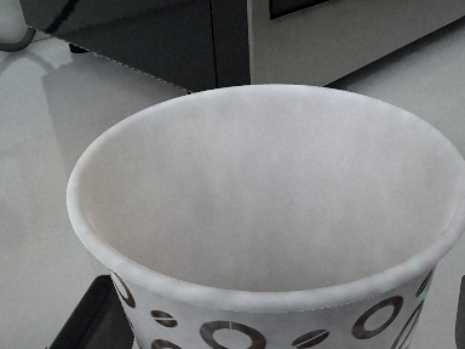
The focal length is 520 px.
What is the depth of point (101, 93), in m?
0.432
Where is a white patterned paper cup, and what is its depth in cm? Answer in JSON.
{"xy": [276, 239], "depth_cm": 17.7}
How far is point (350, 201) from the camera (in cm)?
16.2
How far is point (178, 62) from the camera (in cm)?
37.0
